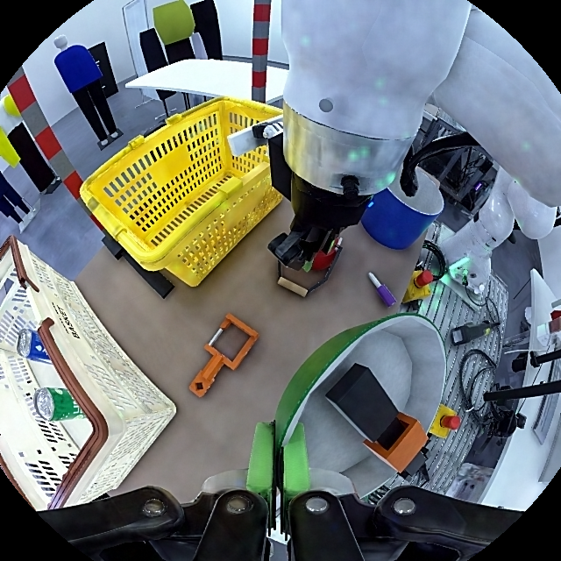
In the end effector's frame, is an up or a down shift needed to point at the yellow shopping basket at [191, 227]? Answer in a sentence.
To aim directly at the yellow shopping basket at [191, 227], the end effector must shift, in its own frame, up.
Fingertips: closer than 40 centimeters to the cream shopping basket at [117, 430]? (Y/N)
Y.
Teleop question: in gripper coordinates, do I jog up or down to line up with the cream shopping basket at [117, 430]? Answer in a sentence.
In the gripper frame, pointing straight at the cream shopping basket at [117, 430] requires the gripper to move down.
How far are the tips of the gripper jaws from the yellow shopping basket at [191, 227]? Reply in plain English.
Straight-line range from the fingertips to the yellow shopping basket at [191, 227]: 221 millimeters.
